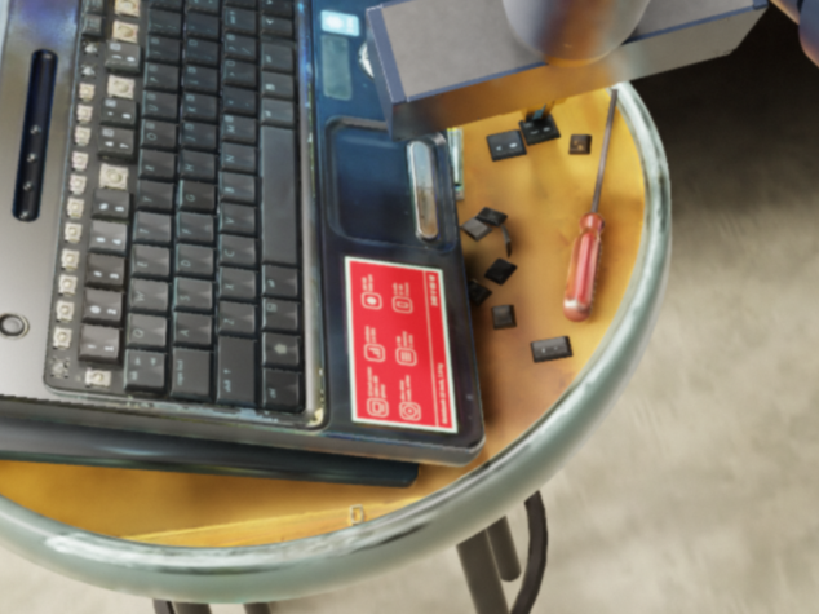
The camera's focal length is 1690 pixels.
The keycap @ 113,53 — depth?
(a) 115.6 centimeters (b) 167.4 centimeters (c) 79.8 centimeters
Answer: c
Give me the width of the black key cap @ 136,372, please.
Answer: 1.8 centimeters
